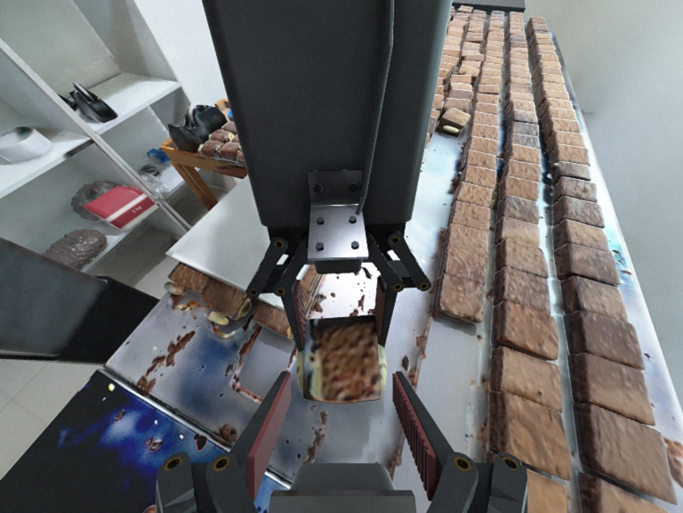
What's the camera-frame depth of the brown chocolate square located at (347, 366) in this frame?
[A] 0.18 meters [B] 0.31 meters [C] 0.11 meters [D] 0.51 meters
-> A
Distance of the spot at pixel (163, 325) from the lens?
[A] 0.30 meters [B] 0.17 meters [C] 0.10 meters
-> A
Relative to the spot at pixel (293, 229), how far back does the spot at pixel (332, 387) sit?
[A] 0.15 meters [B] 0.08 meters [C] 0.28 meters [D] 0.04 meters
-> D
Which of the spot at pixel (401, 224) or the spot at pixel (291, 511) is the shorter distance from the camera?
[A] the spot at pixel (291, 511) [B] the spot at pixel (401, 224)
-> A
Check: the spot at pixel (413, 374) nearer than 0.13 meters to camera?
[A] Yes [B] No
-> B
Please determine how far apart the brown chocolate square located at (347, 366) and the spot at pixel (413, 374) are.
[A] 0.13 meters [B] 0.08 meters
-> A
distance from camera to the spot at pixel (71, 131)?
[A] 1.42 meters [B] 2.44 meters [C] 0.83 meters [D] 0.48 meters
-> C
